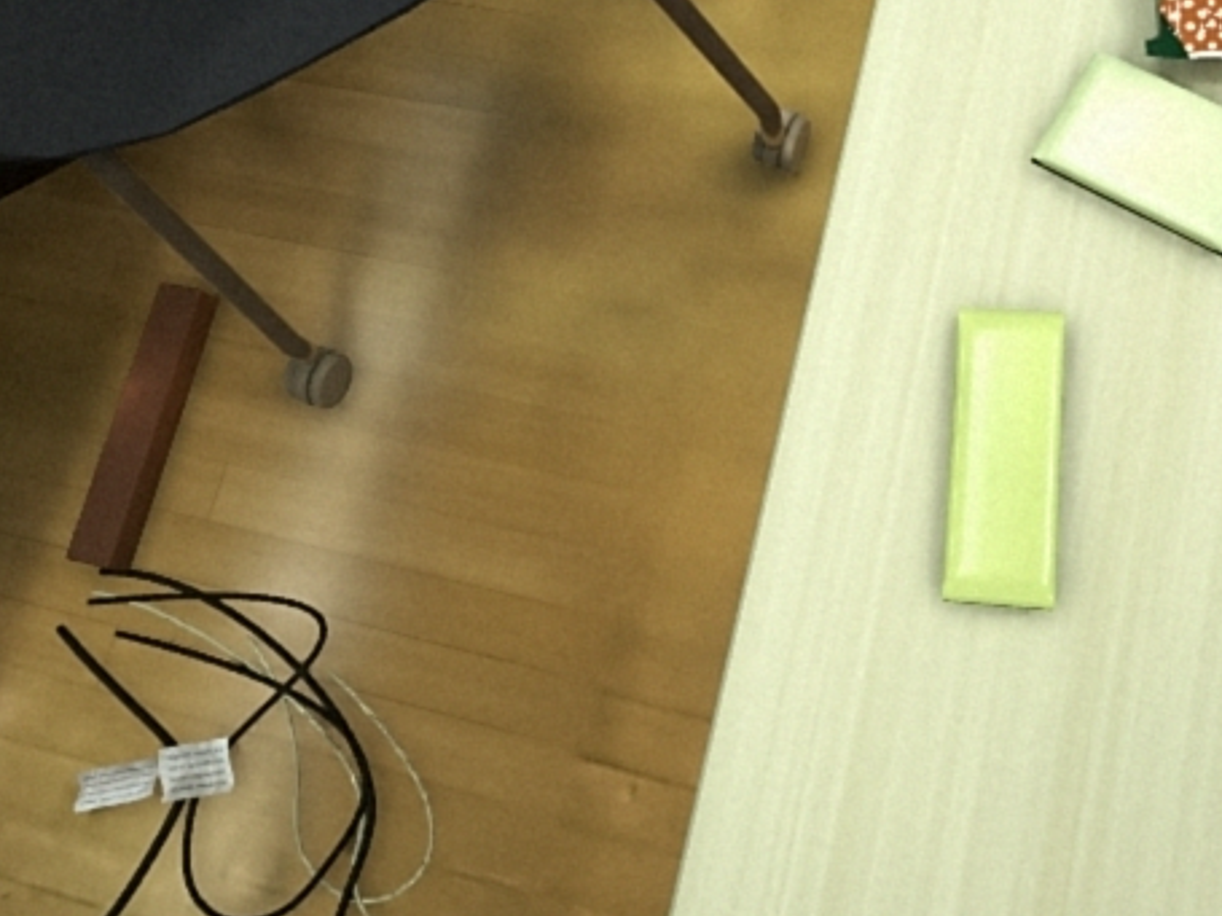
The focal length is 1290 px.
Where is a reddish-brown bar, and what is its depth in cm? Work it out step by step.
Location: (103, 522)
Opposite edges: (96, 566), (189, 287)
Size in pixels = sqrt((189 - 96)^2 + (566 - 287)^2) = 294 px
True size ≈ 27.9 cm
Distance = focal length * true size / size in pixels = 1290 * 27.9 / 294 = 122.4 cm
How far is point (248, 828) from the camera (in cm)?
115.8
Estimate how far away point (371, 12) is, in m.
0.887
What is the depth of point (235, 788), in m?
1.170
